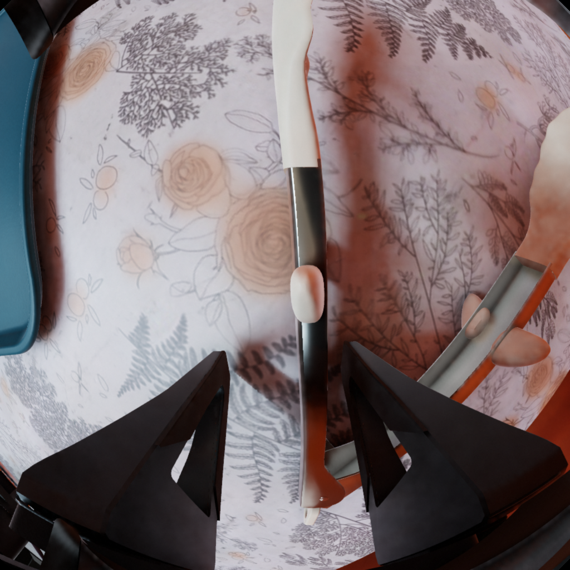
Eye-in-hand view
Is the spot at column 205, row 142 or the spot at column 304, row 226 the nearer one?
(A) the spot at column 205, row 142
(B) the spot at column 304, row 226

(B)

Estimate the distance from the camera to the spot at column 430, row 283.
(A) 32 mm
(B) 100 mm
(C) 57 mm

(B)

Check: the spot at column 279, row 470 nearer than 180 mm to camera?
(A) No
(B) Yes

(B)

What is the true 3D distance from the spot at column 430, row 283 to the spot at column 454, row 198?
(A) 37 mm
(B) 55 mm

(A)

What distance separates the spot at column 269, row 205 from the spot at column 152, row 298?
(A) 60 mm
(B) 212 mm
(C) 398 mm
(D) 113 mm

(A)

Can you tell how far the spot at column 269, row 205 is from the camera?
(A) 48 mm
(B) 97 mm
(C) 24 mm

(B)

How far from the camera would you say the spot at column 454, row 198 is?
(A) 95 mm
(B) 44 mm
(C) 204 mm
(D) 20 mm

(A)

